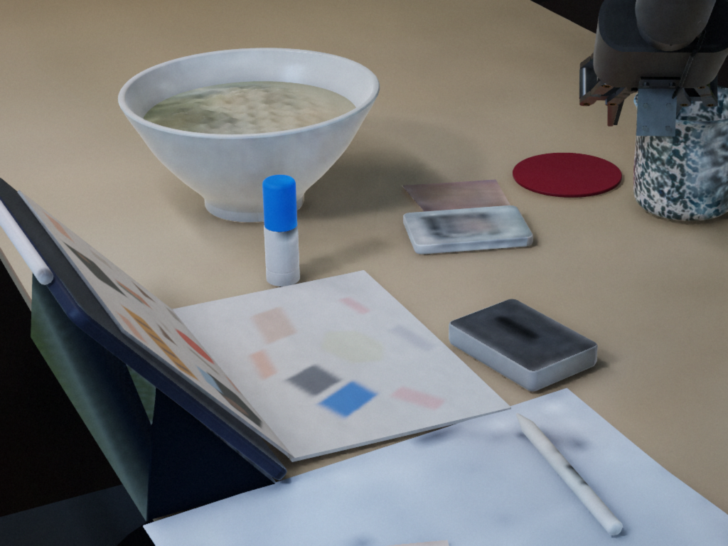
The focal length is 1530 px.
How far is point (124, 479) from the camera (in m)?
0.894
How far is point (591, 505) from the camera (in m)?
0.856
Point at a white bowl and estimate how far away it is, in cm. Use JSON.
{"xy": [308, 102], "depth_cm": 123.9}
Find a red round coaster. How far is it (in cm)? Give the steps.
Pixel: (574, 180)
Edge pixels: (512, 175), (622, 175)
Apparent span = 622 − 512 = 110 px
Actual span ≈ 9.2 cm
Distance = focal length × actual span ÷ apparent span = 1530 × 9.2 ÷ 110 = 128.0 cm
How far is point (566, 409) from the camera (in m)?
0.962
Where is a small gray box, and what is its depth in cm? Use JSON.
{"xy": [519, 355], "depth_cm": 99.4}
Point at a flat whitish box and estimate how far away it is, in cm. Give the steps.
Pixel: (496, 228)
Edge pixels: (408, 234), (527, 224)
Apparent span = √((527 − 408)² + (234 − 224)²) = 119 px
Actual span ≈ 9.4 cm
Distance = focal length × actual span ÷ apparent span = 1530 × 9.4 ÷ 119 = 120.9 cm
